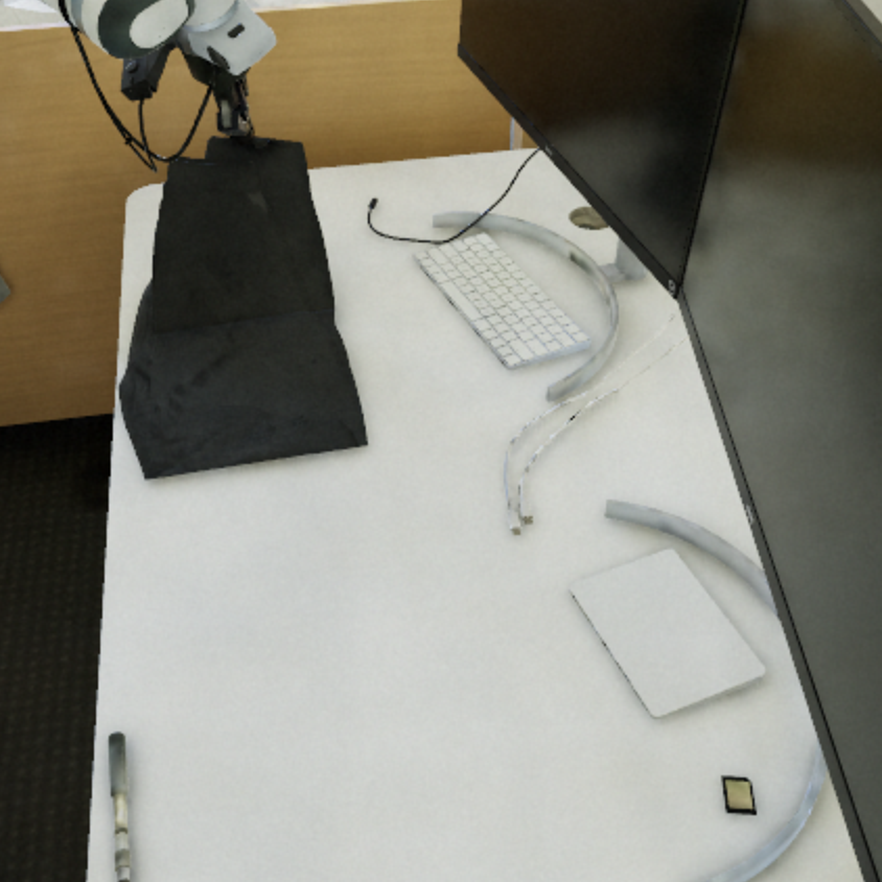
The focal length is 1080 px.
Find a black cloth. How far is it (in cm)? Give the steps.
Position in the image: (266, 329)
Edge pixels: (136, 315), (332, 284)
Size in the image = √((332 − 136)² + (315 − 284)²) = 198 px
True size ≈ 25.2 cm
Depth = focal length × true size / size in the image = 1080 × 25.2 / 198 = 137.5 cm
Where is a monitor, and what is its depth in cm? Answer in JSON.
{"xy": [860, 331], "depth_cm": 64.8}
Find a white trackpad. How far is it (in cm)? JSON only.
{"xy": [653, 638], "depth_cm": 98.5}
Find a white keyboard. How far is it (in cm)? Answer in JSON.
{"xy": [521, 341], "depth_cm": 131.7}
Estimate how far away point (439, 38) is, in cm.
164.6
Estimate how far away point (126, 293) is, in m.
1.423
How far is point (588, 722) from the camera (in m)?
0.929
